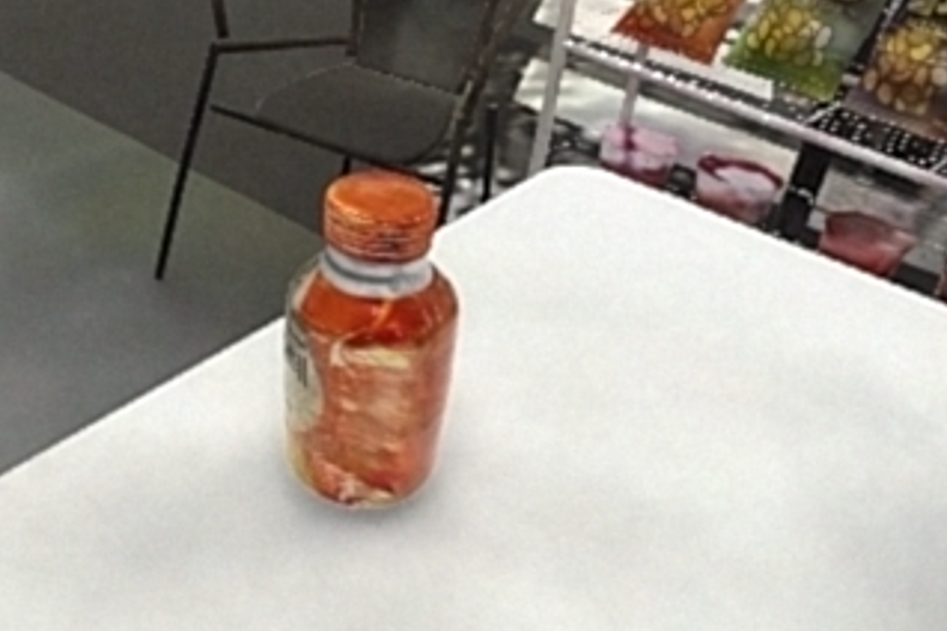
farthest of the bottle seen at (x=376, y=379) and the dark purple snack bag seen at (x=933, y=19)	the dark purple snack bag
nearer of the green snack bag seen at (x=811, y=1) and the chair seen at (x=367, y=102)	the green snack bag
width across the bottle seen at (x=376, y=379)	0.06 meters
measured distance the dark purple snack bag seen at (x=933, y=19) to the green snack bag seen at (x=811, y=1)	0.15 meters
